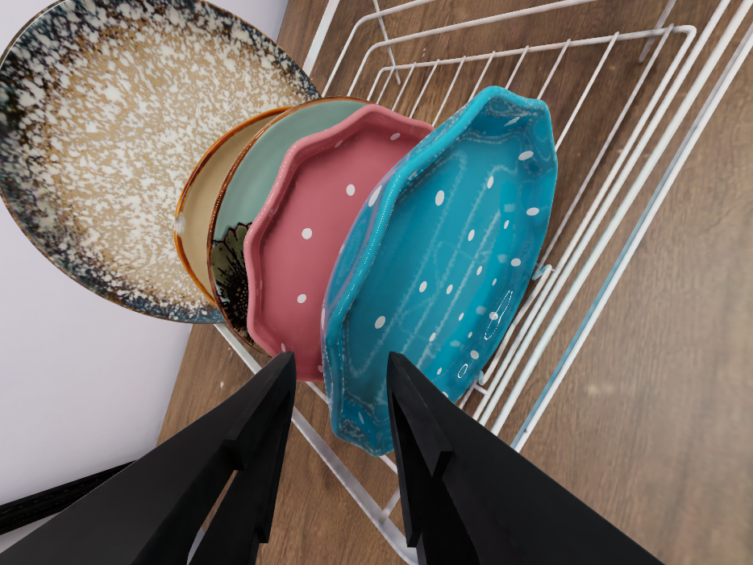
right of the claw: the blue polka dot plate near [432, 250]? yes
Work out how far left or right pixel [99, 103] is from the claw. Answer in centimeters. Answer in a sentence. Relative to the jaws, the side-to-side position of pixel [99, 103] is 17.6 centimetres to the left.
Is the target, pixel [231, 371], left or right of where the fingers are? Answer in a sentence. Pixel [231, 371] is positioned to the gripper's left.
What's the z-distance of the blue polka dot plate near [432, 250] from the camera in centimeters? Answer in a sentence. The blue polka dot plate near [432, 250] has a depth from the camera of 12.1 centimetres.
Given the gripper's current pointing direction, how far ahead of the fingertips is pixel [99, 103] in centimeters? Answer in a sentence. The fingertips would draw level with pixel [99, 103] after a forward move of 13.5 centimetres.
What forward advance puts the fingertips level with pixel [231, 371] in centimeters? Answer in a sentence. To be level with pixel [231, 371], the gripper must still advance 23.1 centimetres.
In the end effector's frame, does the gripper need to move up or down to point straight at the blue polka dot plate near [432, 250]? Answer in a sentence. For pointing at the blue polka dot plate near [432, 250], the required vertical shift in the end effector's frame is up.
